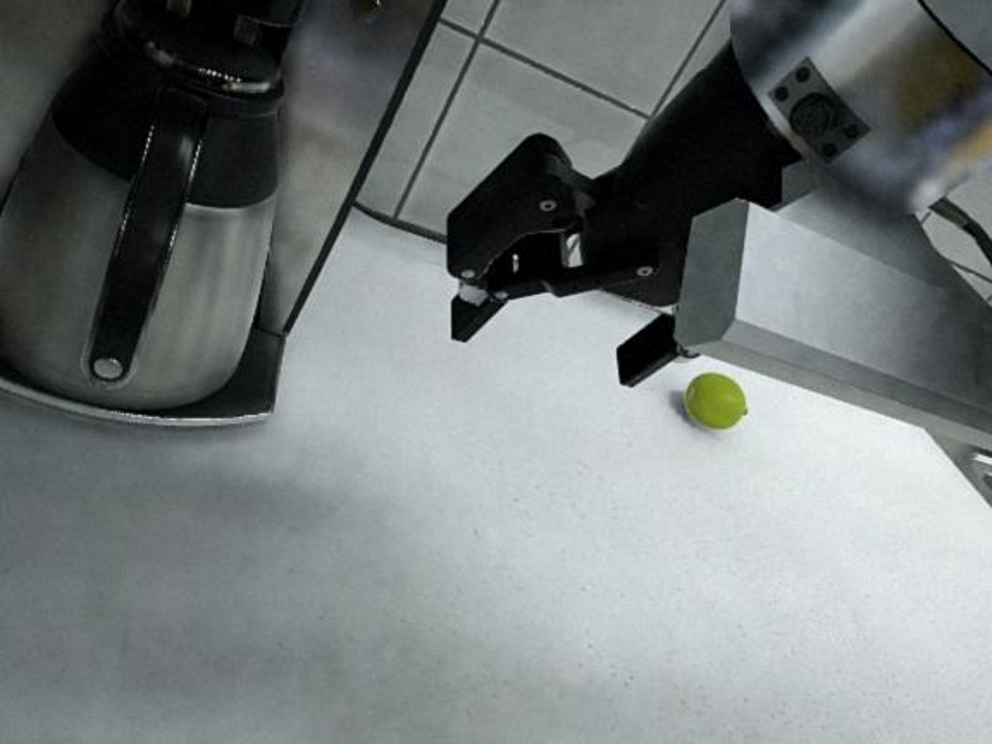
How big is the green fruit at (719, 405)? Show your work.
Actual size ~ 6.1 cm
Edge pixels: (693, 379), (737, 423)
Size in pixels = sqrt((737 - 693)**2 + (423 - 379)**2) = 62 px
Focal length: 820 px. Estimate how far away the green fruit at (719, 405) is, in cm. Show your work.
Distance = focal length * actual size / size in pixels = 820 * 6.1 / 62 = 80.7 cm
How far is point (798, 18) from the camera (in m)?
0.22
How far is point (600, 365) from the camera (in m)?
0.83
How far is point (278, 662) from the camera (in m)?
0.41
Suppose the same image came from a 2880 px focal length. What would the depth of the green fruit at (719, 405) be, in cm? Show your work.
Distance = focal length * actual size / size in pixels = 2880 * 6.1 / 62 = 283.4 cm
